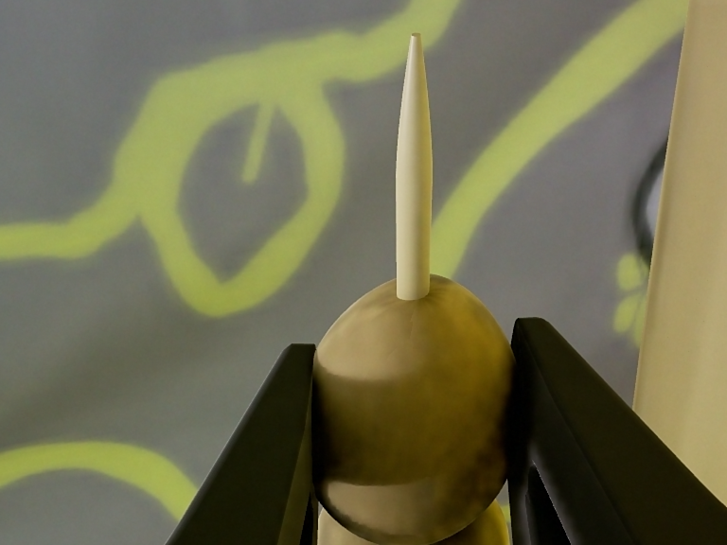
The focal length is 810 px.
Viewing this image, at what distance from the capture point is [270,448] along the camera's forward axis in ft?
0.216

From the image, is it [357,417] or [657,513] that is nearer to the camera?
[657,513]

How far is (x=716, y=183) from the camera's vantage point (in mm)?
211

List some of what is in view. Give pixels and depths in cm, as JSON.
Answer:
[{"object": "thin wooden skewer", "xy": [416, 110], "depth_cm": 6.2}]

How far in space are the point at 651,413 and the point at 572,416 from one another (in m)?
0.231

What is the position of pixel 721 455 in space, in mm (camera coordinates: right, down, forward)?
(103, 53, 234)

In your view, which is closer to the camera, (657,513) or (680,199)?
(657,513)

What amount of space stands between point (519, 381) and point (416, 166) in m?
0.029

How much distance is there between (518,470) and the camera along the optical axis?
0.272 feet

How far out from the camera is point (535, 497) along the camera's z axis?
0.079 meters

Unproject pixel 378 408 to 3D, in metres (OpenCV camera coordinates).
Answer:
(0.001, 0.012, 0.073)

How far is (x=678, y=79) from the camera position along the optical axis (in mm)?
220

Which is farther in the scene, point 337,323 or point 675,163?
point 675,163

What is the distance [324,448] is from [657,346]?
0.211 m

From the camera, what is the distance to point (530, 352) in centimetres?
7.7

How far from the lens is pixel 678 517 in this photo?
0.052m

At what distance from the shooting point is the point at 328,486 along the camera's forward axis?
0.259ft

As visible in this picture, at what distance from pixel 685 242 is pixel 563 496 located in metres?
0.185
